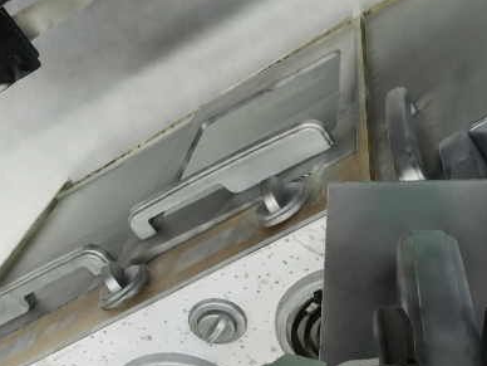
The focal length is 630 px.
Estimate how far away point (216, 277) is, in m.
0.56
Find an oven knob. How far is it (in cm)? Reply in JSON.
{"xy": [119, 276], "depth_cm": 62.5}
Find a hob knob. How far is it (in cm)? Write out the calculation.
Position in the image: (225, 325)
Edge pixels: (198, 329), (235, 322)
Size in pixels = √((235 - 198)² + (329 - 322)²) = 38 px
Physical size ≈ 3.6 cm
Distance from the camera = focal length × physical size / size in pixels = 630 × 3.6 / 38 = 59.7 cm
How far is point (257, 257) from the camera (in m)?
0.54
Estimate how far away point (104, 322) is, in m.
0.60
